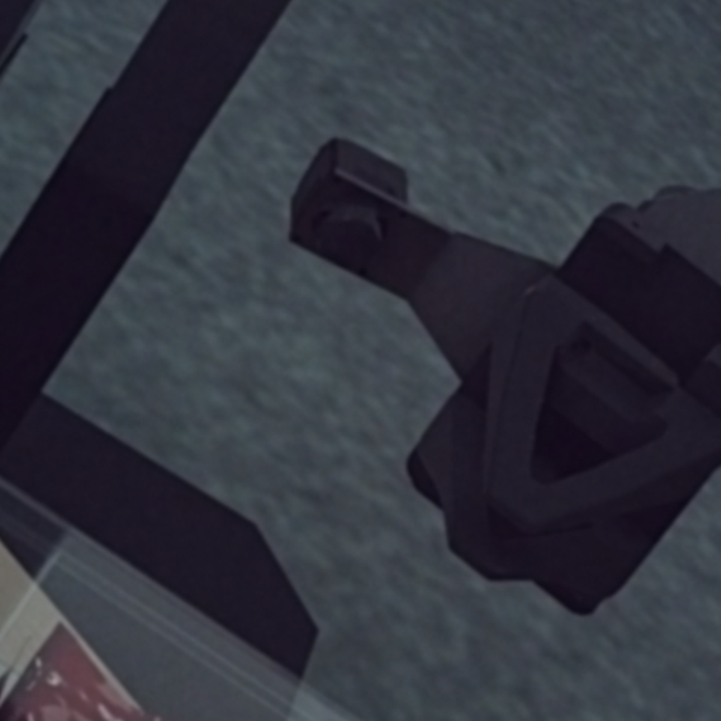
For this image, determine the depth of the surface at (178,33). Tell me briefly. The camera is 130.2 centimeters from the surface at (178,33).
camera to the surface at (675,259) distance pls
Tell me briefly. Around 78.3 centimeters.
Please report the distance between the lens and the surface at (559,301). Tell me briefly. About 76.9 centimeters.
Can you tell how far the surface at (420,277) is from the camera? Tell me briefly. Close to 81.8 centimeters.
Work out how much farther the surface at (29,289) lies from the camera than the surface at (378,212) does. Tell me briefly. The surface at (29,289) is 57.2 centimeters farther back.
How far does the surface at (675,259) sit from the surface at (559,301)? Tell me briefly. About 3.6 centimeters apart.
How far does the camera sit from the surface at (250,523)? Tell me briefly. It's about 183.3 centimeters away.
